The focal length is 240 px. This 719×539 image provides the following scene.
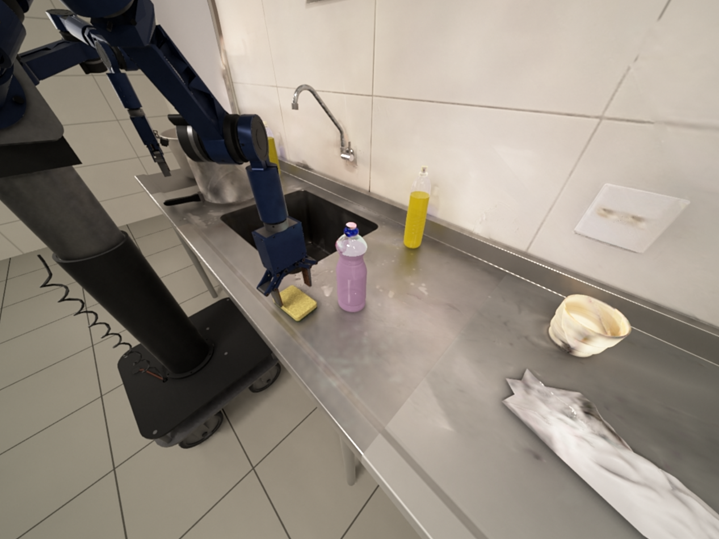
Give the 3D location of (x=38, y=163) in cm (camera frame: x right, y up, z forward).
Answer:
(-61.1, 20.2, 45.6)

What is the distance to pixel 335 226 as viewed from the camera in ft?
3.58

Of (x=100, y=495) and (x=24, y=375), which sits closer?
(x=100, y=495)

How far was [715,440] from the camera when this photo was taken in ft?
1.23

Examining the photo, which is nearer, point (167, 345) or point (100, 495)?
point (167, 345)

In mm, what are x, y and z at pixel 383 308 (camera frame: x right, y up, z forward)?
(59, -94, 579)

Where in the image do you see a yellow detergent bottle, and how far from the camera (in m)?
(411,238), 0.741 m

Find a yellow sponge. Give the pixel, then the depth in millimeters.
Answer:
[295,307], 552 millimeters

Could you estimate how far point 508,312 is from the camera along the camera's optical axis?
0.57m

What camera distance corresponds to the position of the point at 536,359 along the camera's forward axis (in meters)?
0.48

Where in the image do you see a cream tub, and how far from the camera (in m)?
(594, 318), 0.499 m

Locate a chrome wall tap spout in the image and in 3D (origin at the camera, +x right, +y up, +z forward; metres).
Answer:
(299,88), at (-0.181, 0.543, 0.713)

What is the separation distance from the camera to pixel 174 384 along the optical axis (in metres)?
0.96

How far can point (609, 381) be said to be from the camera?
0.45 m

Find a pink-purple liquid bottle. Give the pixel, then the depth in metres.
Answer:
(348, 278), 0.496 metres

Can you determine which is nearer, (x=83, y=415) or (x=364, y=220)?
(x=364, y=220)

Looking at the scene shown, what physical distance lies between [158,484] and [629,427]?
1.57m

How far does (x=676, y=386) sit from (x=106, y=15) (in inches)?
35.91

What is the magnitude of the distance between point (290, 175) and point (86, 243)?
86.7cm

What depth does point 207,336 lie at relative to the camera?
113.0 cm

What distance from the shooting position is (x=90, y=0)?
0.17 metres

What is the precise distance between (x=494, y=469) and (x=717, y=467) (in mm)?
329

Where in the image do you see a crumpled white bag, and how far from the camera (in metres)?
(676, 507), 0.287 metres
